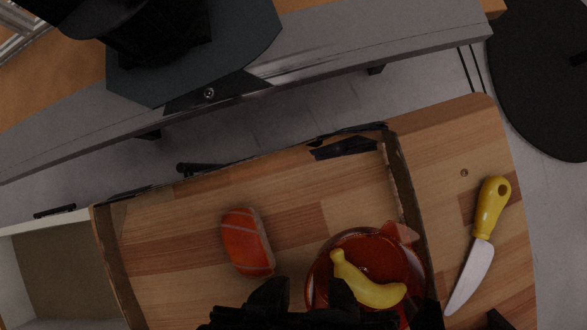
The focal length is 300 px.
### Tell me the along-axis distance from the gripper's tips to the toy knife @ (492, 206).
2.6 centimetres

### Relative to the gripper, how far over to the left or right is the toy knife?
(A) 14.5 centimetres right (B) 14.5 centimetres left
A

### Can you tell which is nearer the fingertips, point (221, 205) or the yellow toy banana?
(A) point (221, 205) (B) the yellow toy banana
B

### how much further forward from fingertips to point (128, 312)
2.3 centimetres

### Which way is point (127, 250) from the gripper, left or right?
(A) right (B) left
B

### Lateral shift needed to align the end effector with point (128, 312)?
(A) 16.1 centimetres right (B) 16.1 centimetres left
B

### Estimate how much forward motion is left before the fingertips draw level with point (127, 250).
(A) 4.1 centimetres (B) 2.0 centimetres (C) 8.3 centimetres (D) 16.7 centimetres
A

